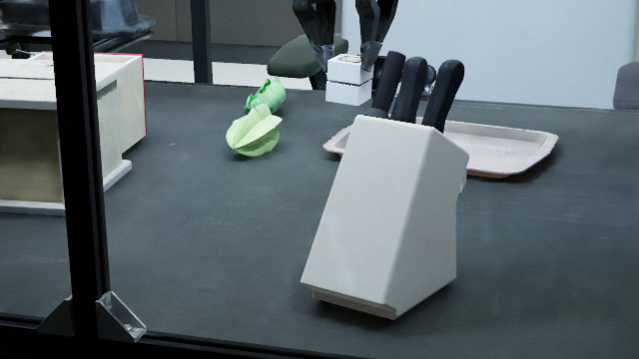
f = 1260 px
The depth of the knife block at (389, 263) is ninety centimetres.
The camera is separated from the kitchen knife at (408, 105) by ninety-four centimetres.
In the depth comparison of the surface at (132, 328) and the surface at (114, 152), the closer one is the surface at (132, 328).
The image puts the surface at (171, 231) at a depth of one hundred eleven centimetres.
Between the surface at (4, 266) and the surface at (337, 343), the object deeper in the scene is the surface at (4, 266).
